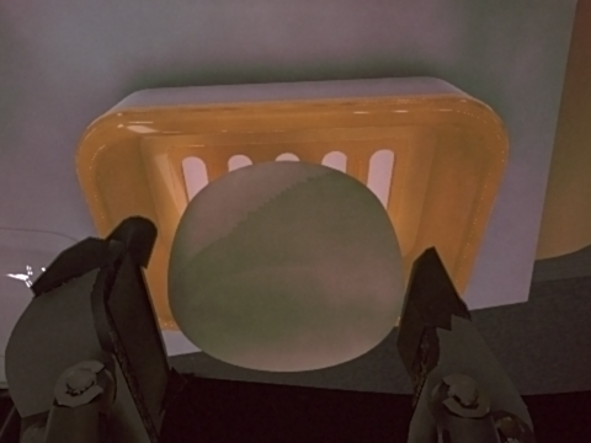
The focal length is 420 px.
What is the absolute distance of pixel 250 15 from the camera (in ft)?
0.427

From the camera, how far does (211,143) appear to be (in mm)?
148

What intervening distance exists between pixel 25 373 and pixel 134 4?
10.7 cm

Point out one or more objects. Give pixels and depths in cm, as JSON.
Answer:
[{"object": "round cream white soap", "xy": [304, 224], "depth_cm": 9.6}]

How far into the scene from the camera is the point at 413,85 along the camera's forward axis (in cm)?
13.1

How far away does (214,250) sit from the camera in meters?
0.097

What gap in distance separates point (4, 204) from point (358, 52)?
0.497ft

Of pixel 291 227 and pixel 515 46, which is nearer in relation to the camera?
pixel 291 227

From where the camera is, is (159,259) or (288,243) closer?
(288,243)

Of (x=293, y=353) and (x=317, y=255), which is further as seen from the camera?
(x=293, y=353)

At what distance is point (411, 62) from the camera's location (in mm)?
142

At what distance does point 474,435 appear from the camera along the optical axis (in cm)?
7.3

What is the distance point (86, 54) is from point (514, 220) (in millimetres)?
175

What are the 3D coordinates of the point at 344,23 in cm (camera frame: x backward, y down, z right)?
(-13.3, -6.2, 1.5)

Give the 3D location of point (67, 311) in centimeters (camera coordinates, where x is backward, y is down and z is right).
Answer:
(-8.0, 1.8, -4.5)

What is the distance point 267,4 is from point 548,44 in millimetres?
90

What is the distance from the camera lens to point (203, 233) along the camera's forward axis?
0.330 ft

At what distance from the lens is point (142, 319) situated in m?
0.104
